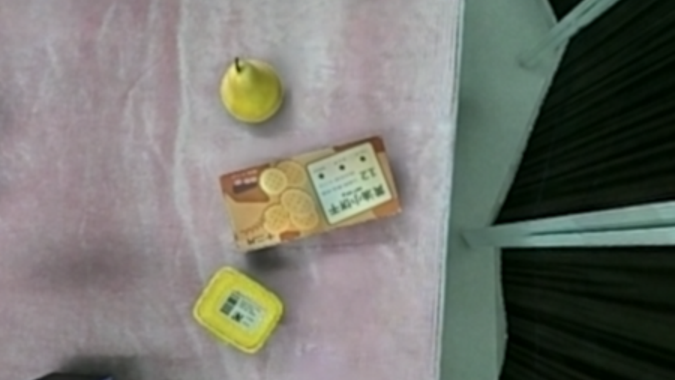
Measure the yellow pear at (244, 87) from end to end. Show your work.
True size ≈ 7.4 cm
Opposite edges: (223, 76), (280, 105)
Size in the image = √((280 − 223)² + (105 − 76)²) = 64 px
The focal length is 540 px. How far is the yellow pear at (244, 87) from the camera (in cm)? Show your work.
Distance from the camera = focal length × true size ÷ size in the image = 540 × 7.4 ÷ 64 = 62.4 cm
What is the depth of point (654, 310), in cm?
64.8
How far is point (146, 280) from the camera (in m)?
0.677
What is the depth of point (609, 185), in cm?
74.2
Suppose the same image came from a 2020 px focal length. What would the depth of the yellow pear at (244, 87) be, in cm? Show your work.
Distance from the camera = focal length × true size ÷ size in the image = 2020 × 7.4 ÷ 64 = 233.6 cm
